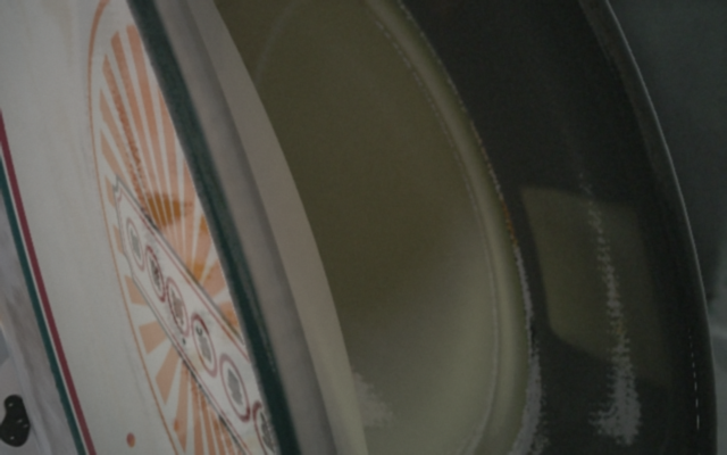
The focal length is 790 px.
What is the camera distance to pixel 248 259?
0.198 feet

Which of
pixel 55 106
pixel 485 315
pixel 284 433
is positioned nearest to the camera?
pixel 284 433

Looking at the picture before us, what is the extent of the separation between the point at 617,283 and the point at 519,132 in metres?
0.024

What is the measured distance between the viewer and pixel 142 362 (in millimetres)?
211

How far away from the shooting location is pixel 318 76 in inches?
6.13

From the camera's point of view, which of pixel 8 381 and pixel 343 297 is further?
pixel 8 381

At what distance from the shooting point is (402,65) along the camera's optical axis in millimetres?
135

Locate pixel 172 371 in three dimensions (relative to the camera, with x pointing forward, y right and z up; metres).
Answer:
(0.184, -0.045, -0.033)

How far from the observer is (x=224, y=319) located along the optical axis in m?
0.136

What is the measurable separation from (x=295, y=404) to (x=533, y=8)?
0.053 metres

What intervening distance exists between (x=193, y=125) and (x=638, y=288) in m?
0.055

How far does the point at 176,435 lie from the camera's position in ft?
0.650

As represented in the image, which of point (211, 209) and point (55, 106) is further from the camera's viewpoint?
point (55, 106)

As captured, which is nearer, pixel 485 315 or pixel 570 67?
pixel 570 67

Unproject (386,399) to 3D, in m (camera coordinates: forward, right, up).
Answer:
(0.180, 0.005, -0.039)

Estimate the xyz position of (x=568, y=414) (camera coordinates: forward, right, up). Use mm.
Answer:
(117, 30, -28)

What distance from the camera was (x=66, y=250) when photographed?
0.225 metres

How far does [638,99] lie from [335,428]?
0.150ft

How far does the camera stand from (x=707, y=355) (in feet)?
0.283

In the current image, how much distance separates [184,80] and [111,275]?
16.3 cm

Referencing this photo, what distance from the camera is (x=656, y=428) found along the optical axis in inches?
3.76

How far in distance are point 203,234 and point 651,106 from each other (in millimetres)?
78

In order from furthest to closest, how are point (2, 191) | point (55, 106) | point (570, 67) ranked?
1. point (2, 191)
2. point (55, 106)
3. point (570, 67)
